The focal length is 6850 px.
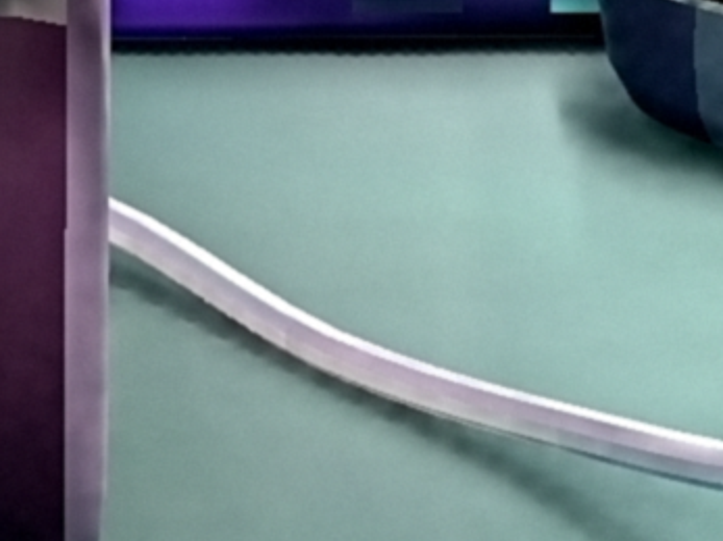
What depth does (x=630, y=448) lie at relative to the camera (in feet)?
1.758

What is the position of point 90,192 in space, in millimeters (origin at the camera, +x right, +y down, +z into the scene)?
(-18, -5, 443)

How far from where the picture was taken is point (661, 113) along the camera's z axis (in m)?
0.644

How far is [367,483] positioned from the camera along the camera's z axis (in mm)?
549

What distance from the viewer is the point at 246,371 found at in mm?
575

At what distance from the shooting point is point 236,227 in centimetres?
61.4

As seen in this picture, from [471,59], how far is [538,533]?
139 millimetres

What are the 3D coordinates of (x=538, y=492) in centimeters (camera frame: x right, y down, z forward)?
(1.4, 1.8, 54.9)

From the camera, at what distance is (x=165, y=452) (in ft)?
1.818

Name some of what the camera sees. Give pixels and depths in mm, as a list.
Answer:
- white charging cable (244, 302): 582 mm

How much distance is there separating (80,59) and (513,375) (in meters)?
0.139

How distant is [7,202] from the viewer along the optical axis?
0.439 m

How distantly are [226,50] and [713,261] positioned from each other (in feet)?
0.251

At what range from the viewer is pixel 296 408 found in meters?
0.566
